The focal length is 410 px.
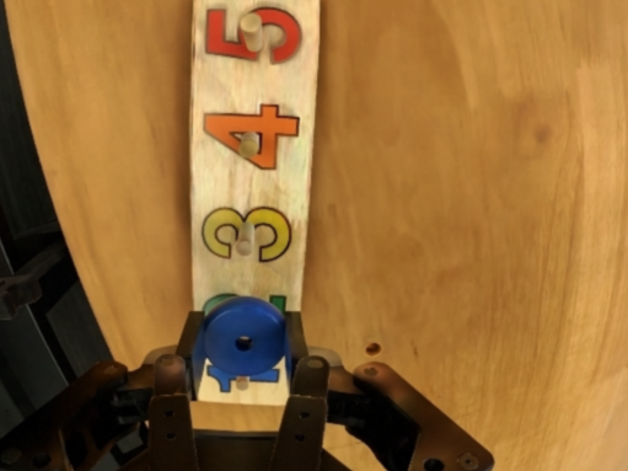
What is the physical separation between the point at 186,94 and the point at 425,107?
0.114 metres

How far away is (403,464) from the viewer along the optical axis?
11.6cm

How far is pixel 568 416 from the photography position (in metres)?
0.283

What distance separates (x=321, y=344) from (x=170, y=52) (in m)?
0.172

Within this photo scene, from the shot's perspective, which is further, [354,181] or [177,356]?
[354,181]

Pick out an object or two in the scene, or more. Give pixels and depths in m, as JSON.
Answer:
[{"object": "wooden peg rack", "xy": [280, 27], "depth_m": 0.160}, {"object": "blue disk", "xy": [225, 356], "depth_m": 0.171}]

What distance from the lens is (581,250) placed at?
0.228m

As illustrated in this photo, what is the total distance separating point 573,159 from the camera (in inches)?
8.14

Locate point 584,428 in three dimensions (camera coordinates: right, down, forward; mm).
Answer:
(249, 174, 294)

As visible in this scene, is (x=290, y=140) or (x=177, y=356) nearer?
(x=177, y=356)

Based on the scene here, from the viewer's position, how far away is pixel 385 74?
0.182m

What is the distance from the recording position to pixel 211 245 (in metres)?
0.189

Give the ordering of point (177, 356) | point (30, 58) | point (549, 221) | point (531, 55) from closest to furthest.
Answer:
point (177, 356), point (30, 58), point (531, 55), point (549, 221)

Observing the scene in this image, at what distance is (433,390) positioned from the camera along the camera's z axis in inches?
9.82

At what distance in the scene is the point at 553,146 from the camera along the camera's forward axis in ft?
0.666

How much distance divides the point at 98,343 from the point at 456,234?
1.175 meters

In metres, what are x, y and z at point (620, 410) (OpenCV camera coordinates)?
(0.293, 0.165, 0.296)

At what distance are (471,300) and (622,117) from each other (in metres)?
0.150
